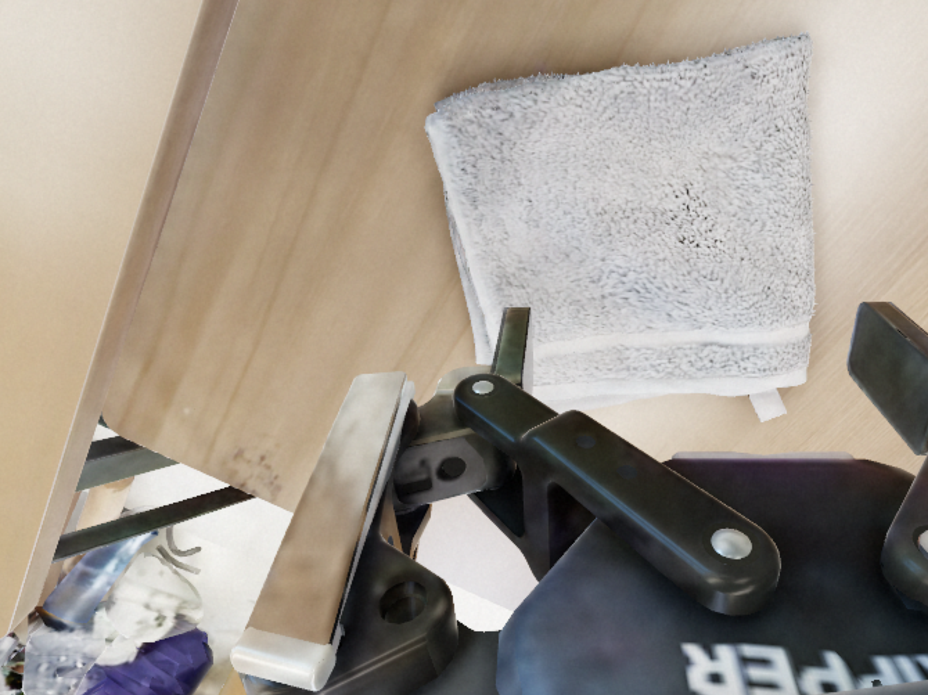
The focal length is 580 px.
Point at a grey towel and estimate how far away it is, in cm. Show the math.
Location: (630, 220)
Opposite edges: (460, 276), (812, 221)
Size in the image = sqrt((812 - 460)**2 + (276 - 221)**2) = 356 px
True size ~ 17.1 cm
Distance from the camera = focal length * true size / size in the image = 580 * 17.1 / 356 = 27.9 cm
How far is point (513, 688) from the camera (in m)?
0.066
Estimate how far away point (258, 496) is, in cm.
38.7
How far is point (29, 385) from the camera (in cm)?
19.5
